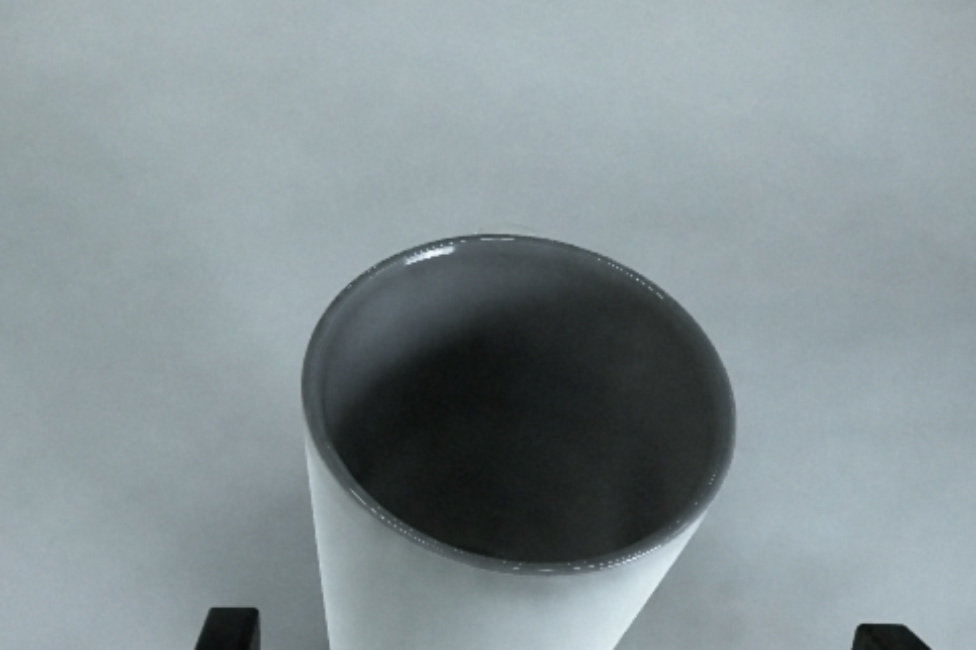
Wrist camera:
- Cam view up-or-down from the gripper axis for the white cup at (483, 394): up
- offset from gripper axis to pixel (574, 128): right 2.4 in / up 3.0 in
- pixel (871, 364) left or right of hand: right
